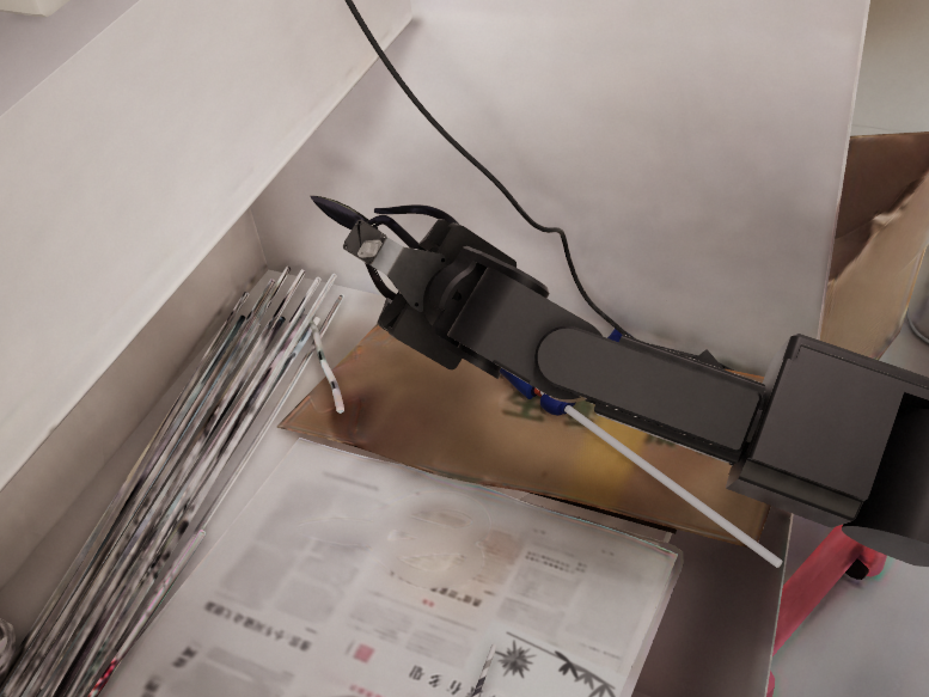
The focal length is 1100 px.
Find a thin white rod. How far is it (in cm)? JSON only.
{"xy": [695, 501], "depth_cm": 89.3}
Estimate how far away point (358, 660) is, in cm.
88.0
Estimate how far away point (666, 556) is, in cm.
90.4
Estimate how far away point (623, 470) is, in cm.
94.1
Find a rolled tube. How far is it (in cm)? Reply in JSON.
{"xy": [328, 286], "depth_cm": 117.8}
